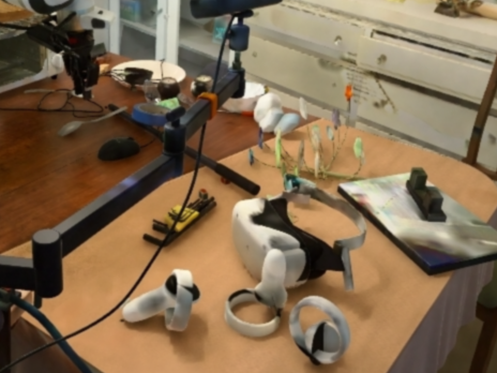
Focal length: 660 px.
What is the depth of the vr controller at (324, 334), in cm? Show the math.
Actual size ~ 8.7 cm
Endpoints: (298, 303), (341, 355)
Size in the image = sqrt((341 - 298)**2 + (355 - 303)**2) = 67 px
Distance = focal length * actual size / size in the image = 660 * 8.7 / 67 = 85.7 cm
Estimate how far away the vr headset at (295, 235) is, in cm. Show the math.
Actual size ~ 22.6 cm
Endpoints: (232, 234), (365, 238)
Size in the image = sqrt((365 - 232)**2 + (238 - 234)**2) = 133 px
Distance = focal length * actual size / size in the image = 660 * 22.6 / 133 = 112.2 cm
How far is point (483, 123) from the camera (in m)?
2.047
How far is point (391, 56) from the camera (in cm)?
247.7
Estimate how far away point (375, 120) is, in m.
2.685
